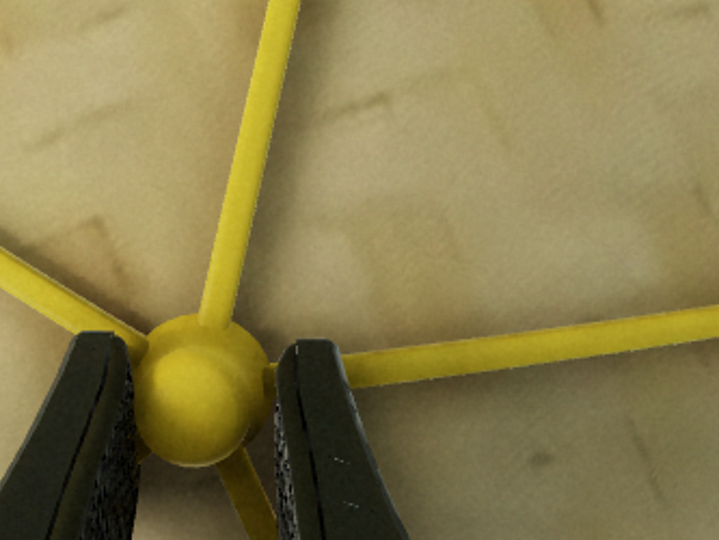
The depth of the surface at (668,409) is 5.4 in.
Between the surface at (147,16) and the surface at (668,409), the distance is 3.6 in.
The depth of the surface at (657,63) is 5.4 in.
